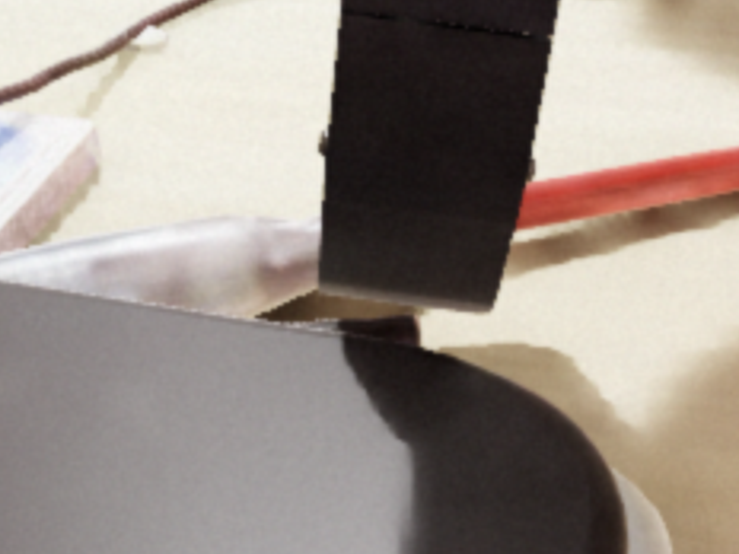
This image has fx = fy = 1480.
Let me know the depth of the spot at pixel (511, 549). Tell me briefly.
The depth of the spot at pixel (511, 549) is 171 mm.
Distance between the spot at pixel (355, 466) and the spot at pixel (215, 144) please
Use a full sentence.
The segment joining the spot at pixel (355, 466) and the spot at pixel (215, 144) has a length of 153 mm.
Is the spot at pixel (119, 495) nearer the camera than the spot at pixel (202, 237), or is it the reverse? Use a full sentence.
Of the spot at pixel (119, 495) and the spot at pixel (202, 237), the one in front from the camera's view is the spot at pixel (119, 495).
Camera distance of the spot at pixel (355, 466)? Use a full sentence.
Seen from the camera, the spot at pixel (355, 466) lies at a depth of 185 mm.
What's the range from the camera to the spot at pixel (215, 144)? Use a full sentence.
The spot at pixel (215, 144) has a depth from the camera of 326 mm.
